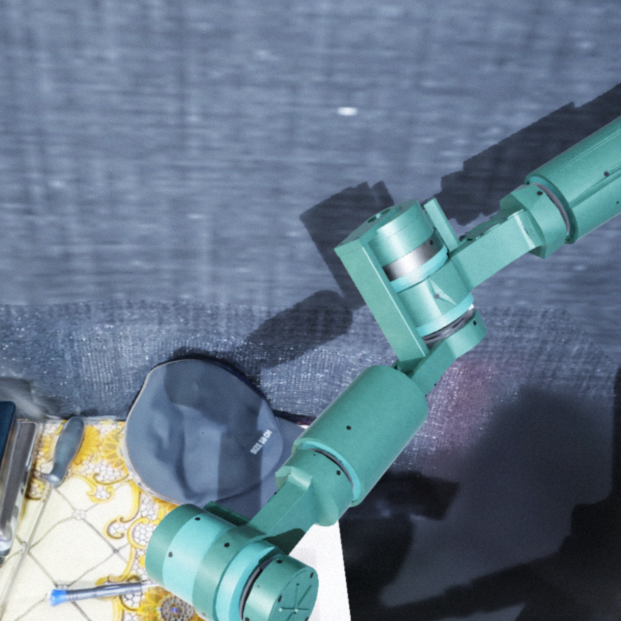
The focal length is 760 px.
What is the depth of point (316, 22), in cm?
72.8
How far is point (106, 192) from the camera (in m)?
0.829
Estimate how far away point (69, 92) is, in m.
0.764
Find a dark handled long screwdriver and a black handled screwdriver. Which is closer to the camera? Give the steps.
Dark handled long screwdriver: at (66, 436), depth ≈ 93.9 cm
Black handled screwdriver: at (67, 596), depth ≈ 78.5 cm
Depths: 78.5 < 93.9
Closer: black handled screwdriver
